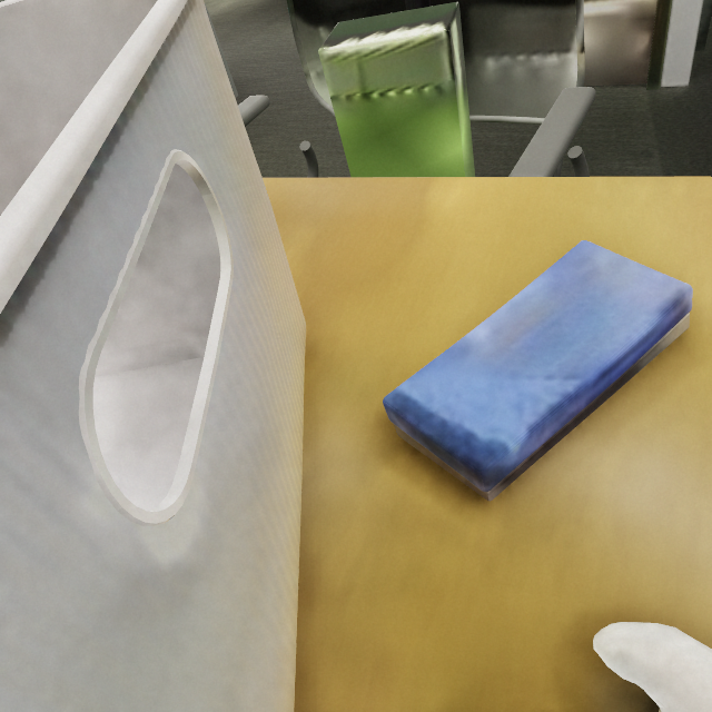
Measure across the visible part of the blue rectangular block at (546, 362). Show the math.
Physical size ~ 5.4 cm
Edges: (499, 309), (591, 413)
Size in pixels = sqrt((591 - 499)**2 + (413 - 309)**2) = 139 px
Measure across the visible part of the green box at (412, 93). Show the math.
Physical size ~ 18.5 cm
Edges: (331, 101), (467, 89)
Size in pixels = sqrt((467 - 331)**2 + (101 - 89)**2) = 137 px
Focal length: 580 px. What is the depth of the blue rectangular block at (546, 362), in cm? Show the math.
Depth = focal length * physical size / size in pixels = 580 * 5.4 / 139 = 22.5 cm
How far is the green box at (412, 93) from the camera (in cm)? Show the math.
Depth = focal length * physical size / size in pixels = 580 * 18.5 / 137 = 78.3 cm
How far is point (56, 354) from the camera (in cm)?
7.8
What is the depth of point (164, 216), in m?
0.249
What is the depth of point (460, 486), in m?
0.212
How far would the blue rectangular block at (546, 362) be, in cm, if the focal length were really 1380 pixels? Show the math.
Depth = focal length * physical size / size in pixels = 1380 * 5.4 / 139 = 53.6 cm
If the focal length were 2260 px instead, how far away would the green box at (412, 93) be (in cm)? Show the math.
Depth = focal length * physical size / size in pixels = 2260 * 18.5 / 137 = 305.2 cm
